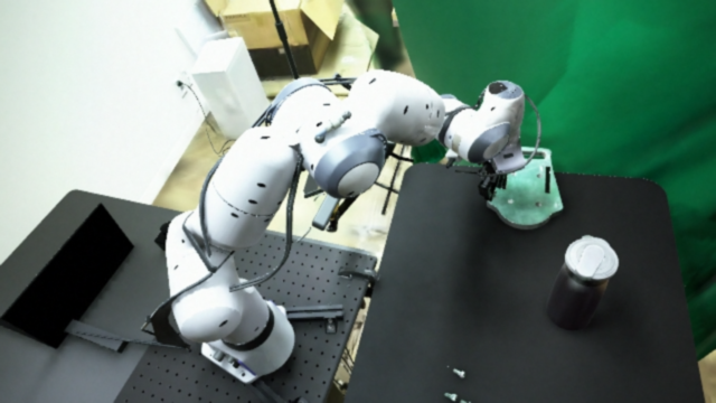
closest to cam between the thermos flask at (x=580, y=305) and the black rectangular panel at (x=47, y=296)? The thermos flask.
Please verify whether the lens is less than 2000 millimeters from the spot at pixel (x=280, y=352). Yes.
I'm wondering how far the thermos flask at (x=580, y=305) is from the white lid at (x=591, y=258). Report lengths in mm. 119 millimeters.
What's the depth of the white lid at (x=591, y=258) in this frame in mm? 800 millimeters.
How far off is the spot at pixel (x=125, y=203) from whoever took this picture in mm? 1501 millimeters.
